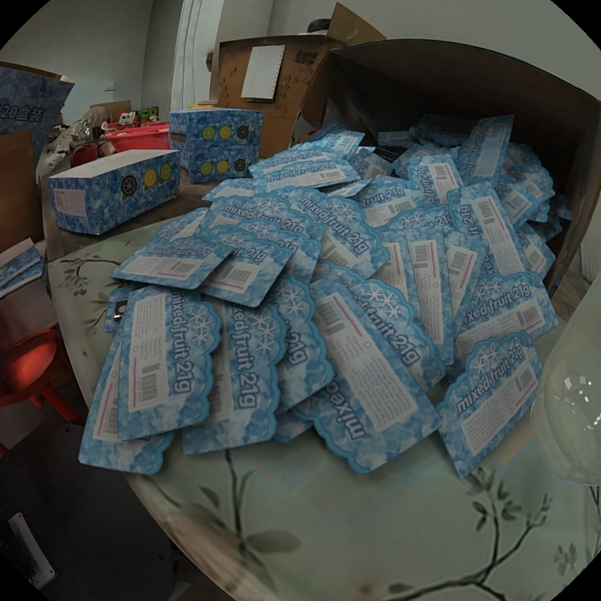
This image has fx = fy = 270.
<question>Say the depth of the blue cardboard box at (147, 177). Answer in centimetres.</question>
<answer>37.0 cm</answer>
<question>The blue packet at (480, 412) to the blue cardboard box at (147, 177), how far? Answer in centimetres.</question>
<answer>53.4 cm</answer>
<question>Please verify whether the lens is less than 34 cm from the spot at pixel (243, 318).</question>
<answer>yes</answer>
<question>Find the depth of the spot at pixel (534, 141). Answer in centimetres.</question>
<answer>39.0 cm</answer>
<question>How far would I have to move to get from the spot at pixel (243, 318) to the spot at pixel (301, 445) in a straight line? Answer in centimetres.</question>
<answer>9.9 cm</answer>
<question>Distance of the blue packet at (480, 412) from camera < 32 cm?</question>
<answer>yes</answer>
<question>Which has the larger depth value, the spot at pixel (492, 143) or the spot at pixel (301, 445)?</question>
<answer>the spot at pixel (492, 143)</answer>
